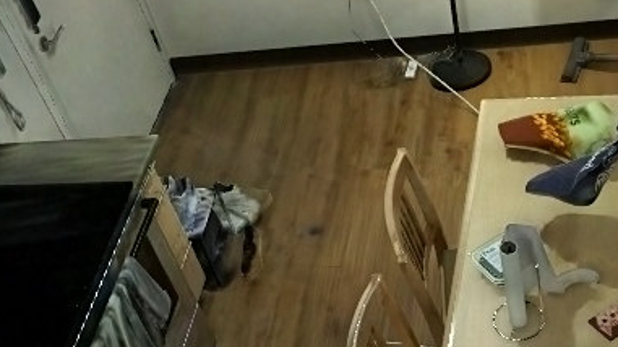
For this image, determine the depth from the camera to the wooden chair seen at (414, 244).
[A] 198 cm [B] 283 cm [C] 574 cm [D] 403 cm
B
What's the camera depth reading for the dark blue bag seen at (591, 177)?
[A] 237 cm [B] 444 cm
A
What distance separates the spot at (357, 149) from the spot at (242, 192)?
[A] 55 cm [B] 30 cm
A
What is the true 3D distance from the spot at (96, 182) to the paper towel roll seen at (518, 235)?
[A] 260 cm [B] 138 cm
B
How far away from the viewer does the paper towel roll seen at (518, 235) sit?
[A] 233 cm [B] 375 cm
A
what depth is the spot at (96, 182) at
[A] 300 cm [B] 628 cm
A
